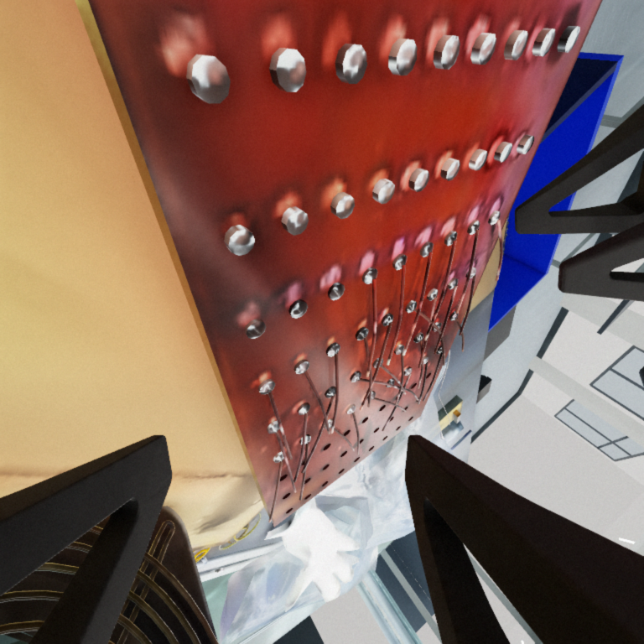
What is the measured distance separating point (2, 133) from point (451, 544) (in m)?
0.131

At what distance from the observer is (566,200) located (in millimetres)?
732

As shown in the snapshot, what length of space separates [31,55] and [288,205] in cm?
6.0

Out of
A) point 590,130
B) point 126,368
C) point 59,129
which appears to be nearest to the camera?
point 59,129

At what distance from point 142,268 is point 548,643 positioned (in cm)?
12.1

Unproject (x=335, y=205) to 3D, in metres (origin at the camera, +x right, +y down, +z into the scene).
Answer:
(0.004, -0.030, 0.082)

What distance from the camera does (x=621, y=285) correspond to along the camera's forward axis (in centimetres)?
12.3

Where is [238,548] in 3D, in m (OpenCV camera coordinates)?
(-0.096, 0.261, 0.361)

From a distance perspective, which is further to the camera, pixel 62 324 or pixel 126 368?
pixel 126 368

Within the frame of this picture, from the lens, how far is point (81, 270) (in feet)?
0.309

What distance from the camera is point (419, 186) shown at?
9.6 centimetres

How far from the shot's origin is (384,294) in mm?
125

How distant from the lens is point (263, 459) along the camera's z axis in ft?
0.477

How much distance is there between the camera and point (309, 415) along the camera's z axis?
0.148m

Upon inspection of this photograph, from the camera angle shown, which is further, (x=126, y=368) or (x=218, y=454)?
(x=218, y=454)

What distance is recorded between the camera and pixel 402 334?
15.7 cm

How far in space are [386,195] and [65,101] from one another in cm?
8.1
